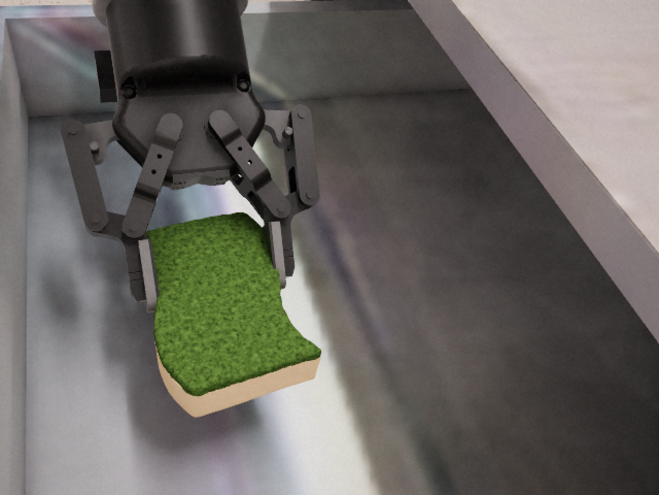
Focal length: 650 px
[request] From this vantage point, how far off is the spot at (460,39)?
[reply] The camera is separated from the spot at (460,39) by 31 cm.
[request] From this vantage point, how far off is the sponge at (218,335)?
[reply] The camera is separated from the sponge at (218,335) by 33 cm.
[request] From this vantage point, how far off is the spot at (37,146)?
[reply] The camera is separated from the spot at (37,146) by 52 cm.
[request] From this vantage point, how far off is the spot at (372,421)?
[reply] The camera is separated from the spot at (372,421) by 39 cm.
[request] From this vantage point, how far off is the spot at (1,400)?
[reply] The camera is separated from the spot at (1,400) by 31 cm.
